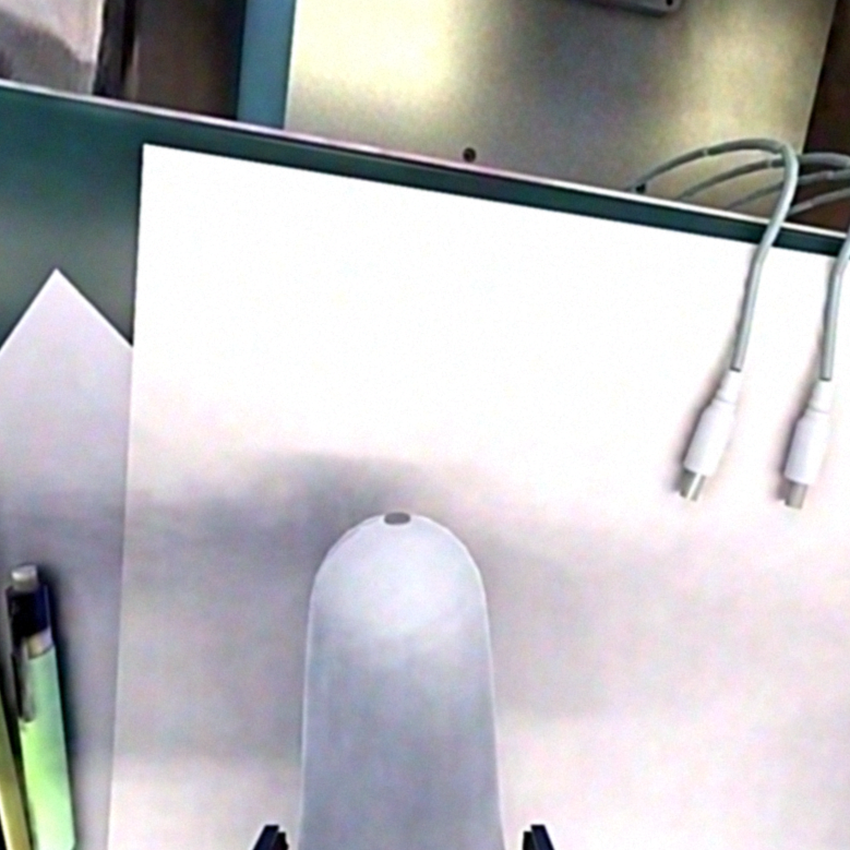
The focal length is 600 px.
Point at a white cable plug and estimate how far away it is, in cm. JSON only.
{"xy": [711, 452], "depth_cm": 19.9}
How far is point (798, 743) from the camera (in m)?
0.241
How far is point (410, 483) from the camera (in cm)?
19.4
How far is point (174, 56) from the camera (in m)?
0.500
